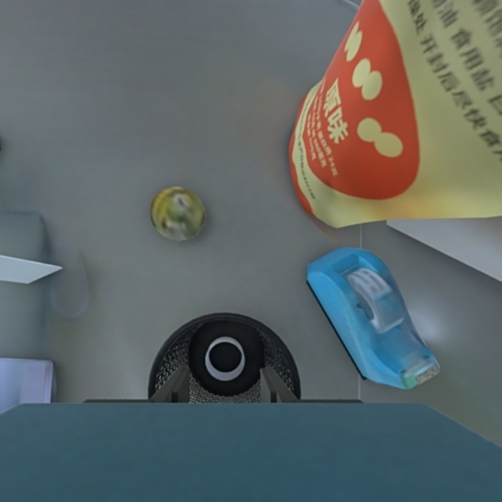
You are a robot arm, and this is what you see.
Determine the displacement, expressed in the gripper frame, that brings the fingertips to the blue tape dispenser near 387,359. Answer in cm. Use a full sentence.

Reaching the blue tape dispenser near 387,359 means the fingers travel 12.8 cm to the right, 0.5 cm up and 4.4 cm forward.

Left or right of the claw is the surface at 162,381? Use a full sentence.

Compared with the jaws, the surface at 162,381 is off to the left.

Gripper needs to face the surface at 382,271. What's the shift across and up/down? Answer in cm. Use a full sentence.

The in-plane displacement between the gripper axis and the surface at 382,271 amounts to 12.0 cm to the right and 7.4 cm up.

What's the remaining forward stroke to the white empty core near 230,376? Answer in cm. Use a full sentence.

Moving straight along its axis, the tool tip reaches the level of the white empty core near 230,376 after 7.3 cm.

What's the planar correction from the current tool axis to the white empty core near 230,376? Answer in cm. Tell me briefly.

Go 0.4 cm to the right and 1.6 cm down.

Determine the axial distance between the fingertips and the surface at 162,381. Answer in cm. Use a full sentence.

Only counting the approach direction, the surface at 162,381 is forward of the fingertip plane by 1.0 cm.

